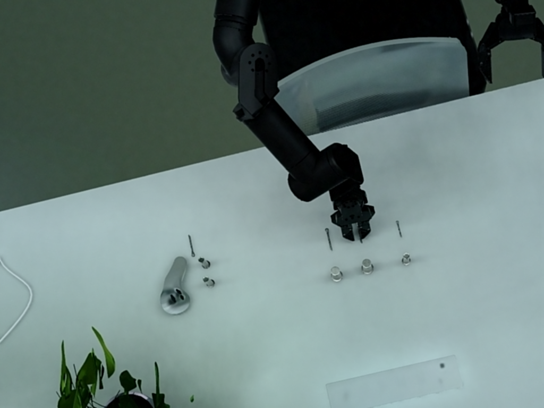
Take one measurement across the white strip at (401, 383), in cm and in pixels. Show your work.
Physical size ~ 29.0 cm
Endpoints: (329, 400), (458, 370)
Apparent size = sqrt((458 - 329)**2 + (400 - 370)**2) = 132 px
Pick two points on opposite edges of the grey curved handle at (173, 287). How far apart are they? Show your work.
Physical size ~ 11.0 cm
Endpoints: (172, 265), (176, 313)
Apparent size = sqrt((176 - 172)**2 + (313 - 265)**2) = 48 px
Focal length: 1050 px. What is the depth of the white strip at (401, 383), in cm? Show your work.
Distance = focal length * physical size / apparent size = 1050 * 29.0 / 132 = 230.7 cm
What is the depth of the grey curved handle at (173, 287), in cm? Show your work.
Distance = focal length * physical size / apparent size = 1050 * 11.0 / 48 = 240.6 cm
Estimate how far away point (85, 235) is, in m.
2.47
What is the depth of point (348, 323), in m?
2.35
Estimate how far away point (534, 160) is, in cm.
238.7
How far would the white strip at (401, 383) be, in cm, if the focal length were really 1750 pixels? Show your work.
Distance = focal length * physical size / apparent size = 1750 * 29.0 / 132 = 384.5 cm
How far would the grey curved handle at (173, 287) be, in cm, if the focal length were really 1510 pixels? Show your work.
Distance = focal length * physical size / apparent size = 1510 * 11.0 / 48 = 346.0 cm
